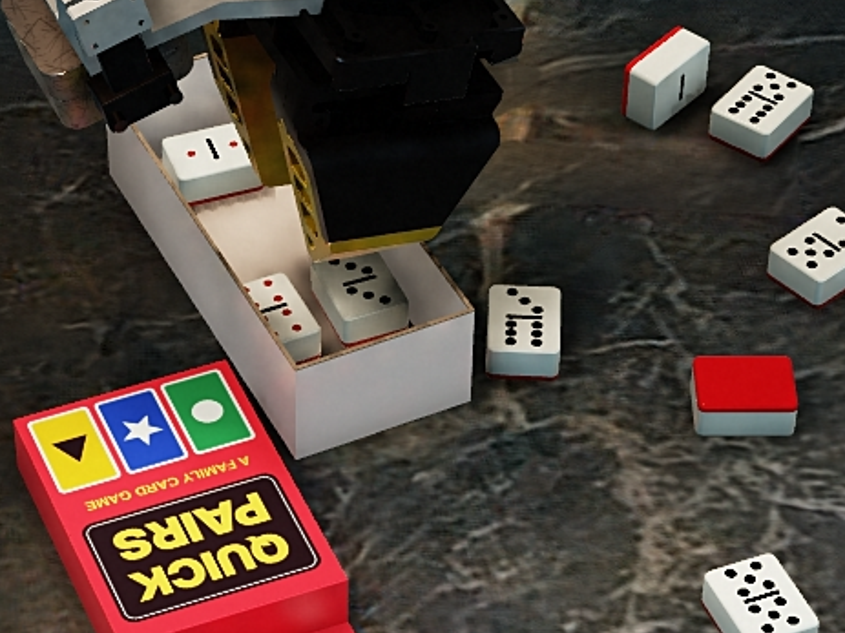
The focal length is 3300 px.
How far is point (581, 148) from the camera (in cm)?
107.4
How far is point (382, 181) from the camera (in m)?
0.92
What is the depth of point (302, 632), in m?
0.93
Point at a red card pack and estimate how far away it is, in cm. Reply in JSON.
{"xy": [239, 564], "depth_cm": 92.8}
